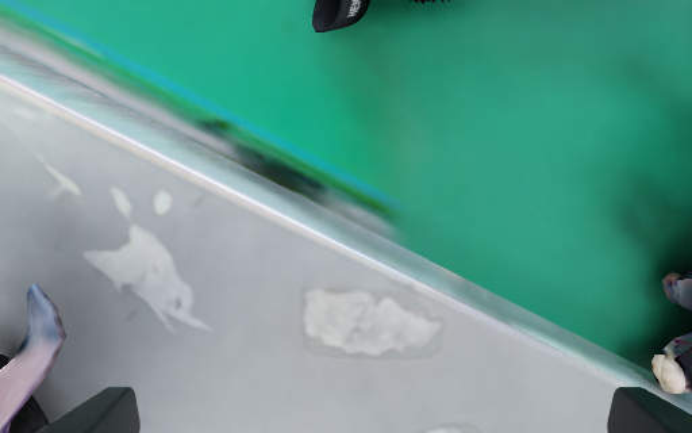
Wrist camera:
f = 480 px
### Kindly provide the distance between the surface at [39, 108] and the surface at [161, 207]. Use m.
I'd say 0.045 m.

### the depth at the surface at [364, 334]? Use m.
Depth: 0.167 m.

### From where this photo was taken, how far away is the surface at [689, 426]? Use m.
0.071 m.

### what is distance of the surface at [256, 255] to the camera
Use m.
0.158 m.

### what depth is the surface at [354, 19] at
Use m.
0.159 m, roughly.

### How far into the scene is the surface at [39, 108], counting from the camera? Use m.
About 0.143 m.

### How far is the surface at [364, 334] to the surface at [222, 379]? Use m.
It's about 0.054 m.

